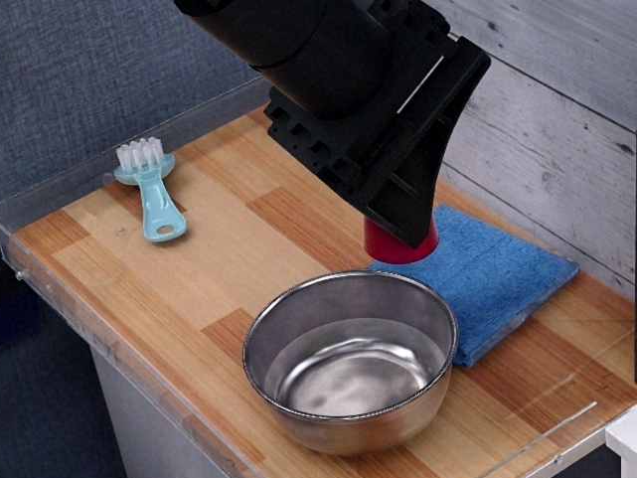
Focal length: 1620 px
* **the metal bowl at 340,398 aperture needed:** 4 in
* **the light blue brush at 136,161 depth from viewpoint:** 42 in
